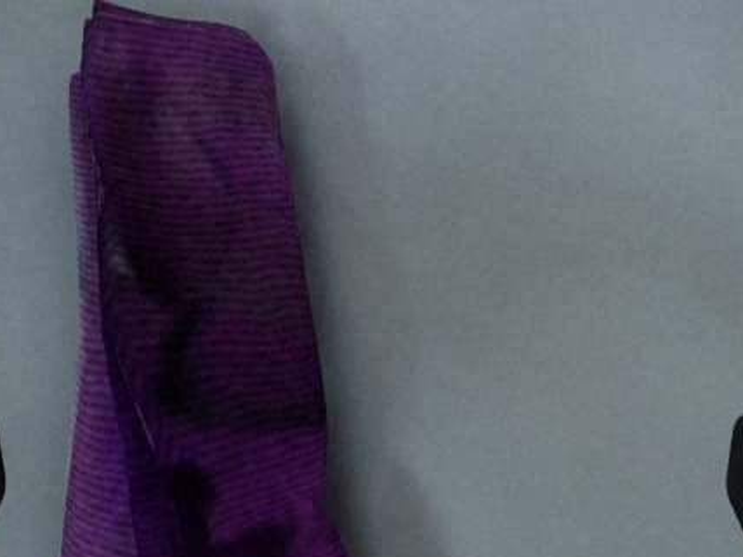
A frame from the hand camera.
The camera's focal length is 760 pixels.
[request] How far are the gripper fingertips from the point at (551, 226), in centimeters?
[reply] My estimate: 9.3 centimeters.
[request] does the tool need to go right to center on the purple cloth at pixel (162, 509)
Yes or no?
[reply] No
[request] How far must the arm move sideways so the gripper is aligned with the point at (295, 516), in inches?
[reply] 0.6 inches to the left or so.
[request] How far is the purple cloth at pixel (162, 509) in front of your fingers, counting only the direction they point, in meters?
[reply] Roughly 0.035 meters.
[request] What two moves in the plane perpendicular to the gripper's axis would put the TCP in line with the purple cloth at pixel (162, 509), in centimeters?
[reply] Move the gripper 3.7 centimeters to the left and 2.8 centimeters down.
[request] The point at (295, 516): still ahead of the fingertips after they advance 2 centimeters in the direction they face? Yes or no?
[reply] Yes
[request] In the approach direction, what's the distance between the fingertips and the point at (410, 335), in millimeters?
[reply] About 75 millimeters along the axis.
